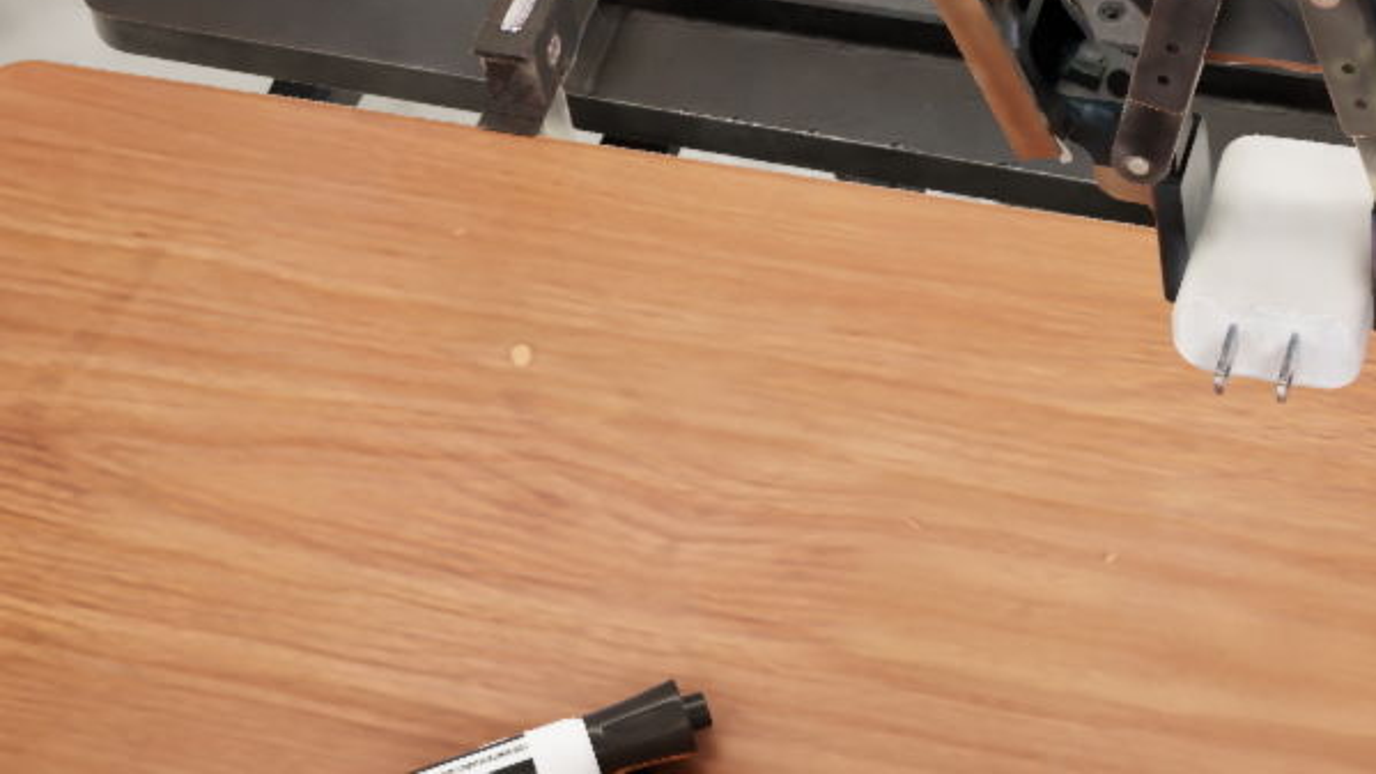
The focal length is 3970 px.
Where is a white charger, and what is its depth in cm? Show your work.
Location: (1255, 244)
Opposite edges: (1264, 380), (1296, 140)
Span in the image = √((1296 − 1264)² + (380 − 140)²) = 242 px
True span ≈ 5.2 cm
Depth = focal length × true span ÷ span in the image = 3970 × 5.2 ÷ 242 = 85.3 cm
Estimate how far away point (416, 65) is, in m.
1.122
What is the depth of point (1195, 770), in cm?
90.8
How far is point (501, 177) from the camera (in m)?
1.060
